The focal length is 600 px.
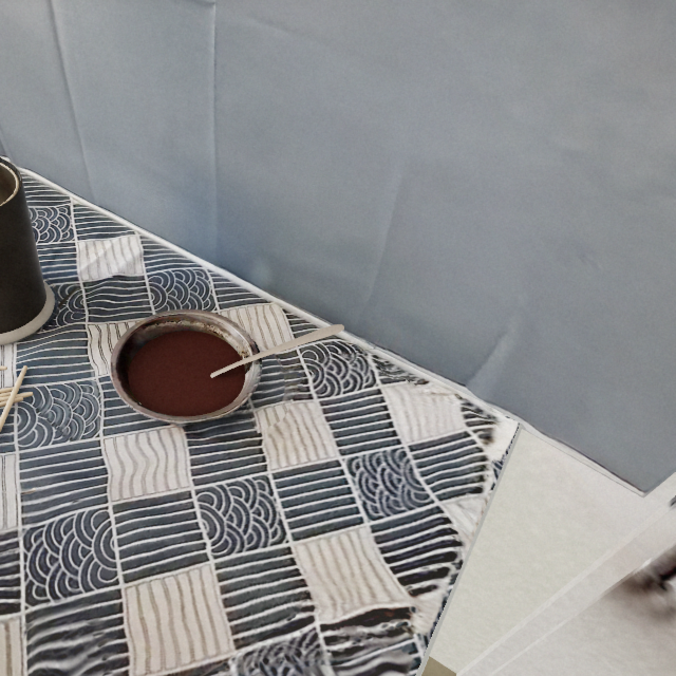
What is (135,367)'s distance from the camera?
2.078 ft

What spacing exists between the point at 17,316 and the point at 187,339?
7.08 inches

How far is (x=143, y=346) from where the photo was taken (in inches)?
25.70

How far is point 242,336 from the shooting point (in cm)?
66.5

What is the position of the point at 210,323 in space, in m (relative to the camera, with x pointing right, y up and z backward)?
(-0.144, 0.016, -0.678)

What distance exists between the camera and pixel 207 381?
2.090ft

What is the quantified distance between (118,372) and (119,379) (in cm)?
1.0

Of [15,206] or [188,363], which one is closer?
[15,206]

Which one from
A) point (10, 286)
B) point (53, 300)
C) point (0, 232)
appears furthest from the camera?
point (53, 300)

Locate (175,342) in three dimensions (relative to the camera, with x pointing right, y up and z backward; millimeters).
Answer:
(-180, -5, -665)

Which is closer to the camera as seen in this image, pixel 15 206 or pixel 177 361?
pixel 15 206

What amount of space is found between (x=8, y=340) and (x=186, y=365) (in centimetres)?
19.5

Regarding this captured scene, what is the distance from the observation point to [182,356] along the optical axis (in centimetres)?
65.4

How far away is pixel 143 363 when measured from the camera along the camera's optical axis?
2.092 ft

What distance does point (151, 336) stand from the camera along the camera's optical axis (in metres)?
0.660

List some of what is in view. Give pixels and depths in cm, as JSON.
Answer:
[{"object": "steel bowl", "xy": [174, 370], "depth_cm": 64.0}, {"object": "beige utensil", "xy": [293, 343], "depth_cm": 64.5}]

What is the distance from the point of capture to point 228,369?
64.1 centimetres

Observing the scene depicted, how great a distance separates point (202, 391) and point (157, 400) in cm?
4.6
